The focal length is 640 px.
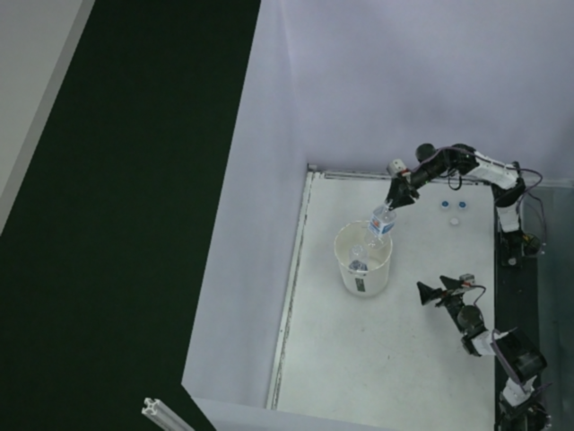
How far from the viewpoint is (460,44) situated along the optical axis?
1.968 meters

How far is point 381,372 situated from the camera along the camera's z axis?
2161 millimetres

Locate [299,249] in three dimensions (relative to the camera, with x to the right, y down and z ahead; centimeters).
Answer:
(4.6, 12.9, 245.9)

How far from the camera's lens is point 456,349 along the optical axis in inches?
85.21

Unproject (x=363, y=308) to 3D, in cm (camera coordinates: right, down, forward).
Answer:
(27.3, 33.0, 228.4)

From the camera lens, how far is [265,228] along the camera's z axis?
1917 mm

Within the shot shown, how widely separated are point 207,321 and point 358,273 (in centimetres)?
85.7

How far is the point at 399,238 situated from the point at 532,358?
2.608ft

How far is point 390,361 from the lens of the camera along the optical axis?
85.62 inches

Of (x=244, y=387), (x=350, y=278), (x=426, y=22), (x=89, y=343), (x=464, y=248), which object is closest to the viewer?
(x=244, y=387)

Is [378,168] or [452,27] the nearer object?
[452,27]

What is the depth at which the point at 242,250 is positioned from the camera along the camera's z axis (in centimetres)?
163.4

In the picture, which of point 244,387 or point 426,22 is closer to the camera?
point 244,387

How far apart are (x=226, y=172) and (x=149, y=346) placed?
1943 mm

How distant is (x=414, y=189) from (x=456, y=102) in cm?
49.9

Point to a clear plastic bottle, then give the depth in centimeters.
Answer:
(372, 237), 202.8 centimeters

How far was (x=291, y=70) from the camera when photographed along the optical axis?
7.062 ft

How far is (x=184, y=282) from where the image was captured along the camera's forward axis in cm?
329.2
